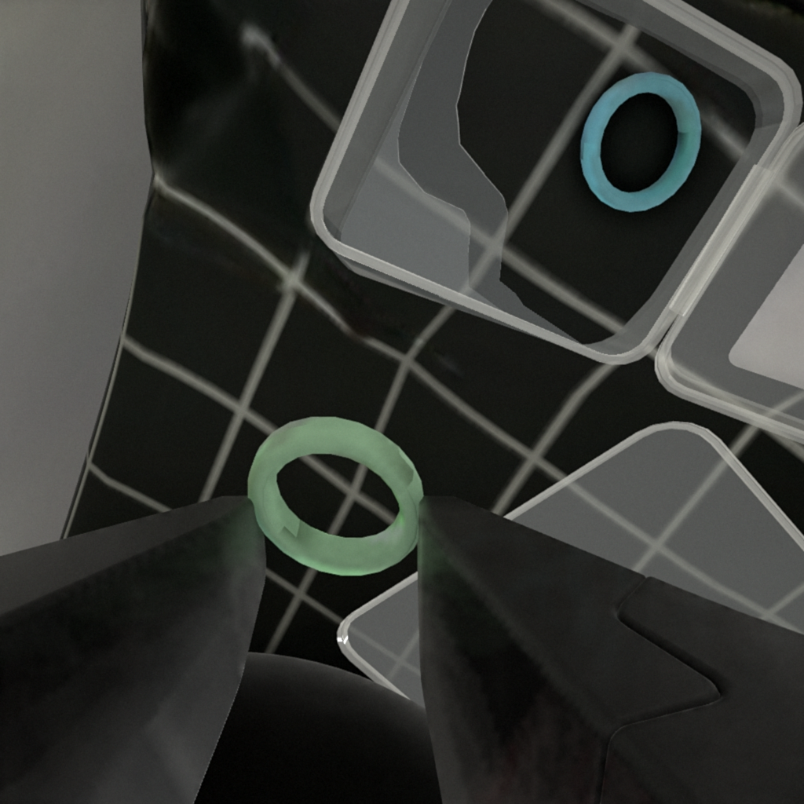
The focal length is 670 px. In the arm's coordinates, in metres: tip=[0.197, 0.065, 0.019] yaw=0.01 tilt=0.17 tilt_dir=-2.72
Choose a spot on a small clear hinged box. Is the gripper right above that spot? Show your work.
Small clear hinged box: pixel (407, 144)
Spot straight below the gripper: (424, 339)
Error right in the image ≈ -0.003 m
Error up in the image ≈ 0.038 m
Image right, in the arm's axes = (cos(yaw), sin(yaw)) = (cos(0.01), sin(0.01)) = (1.000, 0.010)
Image up, in the arm's axes = (-sin(yaw), cos(yaw)) = (-0.010, 1.000)
Move = error right × image right + error up × image up = -0.003 × (1.000, 0.010) + 0.038 × (-0.010, 1.000) = (-0.003, 0.038) m
New position = tip + move = (0.197, 0.065) + (-0.003, 0.038) = (0.194, 0.103) m
Distance to move = √((-0.003)² + 0.038²) = 0.038 m
Lined up (within 0.02 m)? 0.038 ≥ 0.02, so no
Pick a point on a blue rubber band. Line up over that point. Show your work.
Blue rubber band: pixel (676, 97)
Spot straight below the gripper: (424, 339)
Error right in the image ≈ 0.039 m
Error up in the image ≈ 0.046 m
Image right, in the arm's axes = (cos(yaw), sin(yaw)) = (cos(0.01), sin(0.01)) = (1.000, 0.010)
Image up, in the arm's axes = (-sin(yaw), cos(yaw)) = (-0.010, 1.000)
Move = error right × image right + error up × image up = 0.039 × (1.000, 0.010) + 0.046 × (-0.010, 1.000) = (0.039, 0.046) m
New position = tip + move = (0.197, 0.065) + (0.039, 0.046) = (0.236, 0.111) m
Distance to move = √(0.039² + 0.046²) = 0.060 m
Lined up already (within 0.02 m)? 0.060 ≥ 0.02, so no
